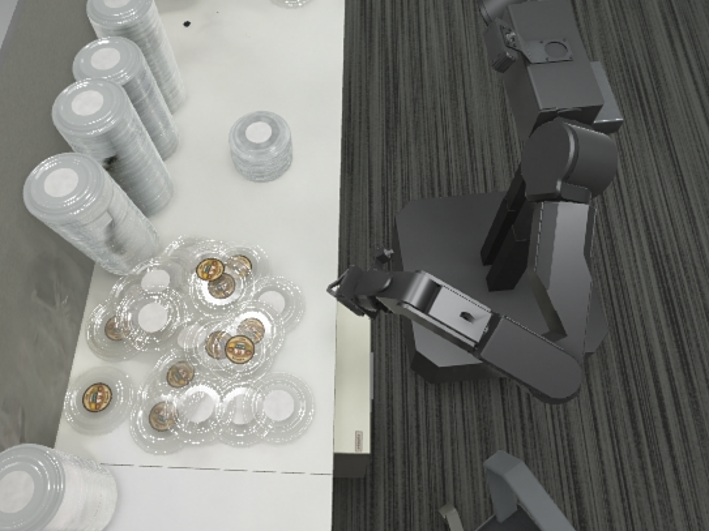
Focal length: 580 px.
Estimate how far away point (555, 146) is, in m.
0.96
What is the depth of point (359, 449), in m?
1.30
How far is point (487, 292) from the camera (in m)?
1.86
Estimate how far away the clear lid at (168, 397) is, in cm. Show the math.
Actual size ~ 12.8 cm
Endpoints: (159, 430), (177, 369)
Size in pixels = sqrt((177 - 159)**2 + (430 - 369)**2) = 64 px
Depth = focal length * actual size / size in pixels = 580 * 12.8 / 64 = 116.0 cm
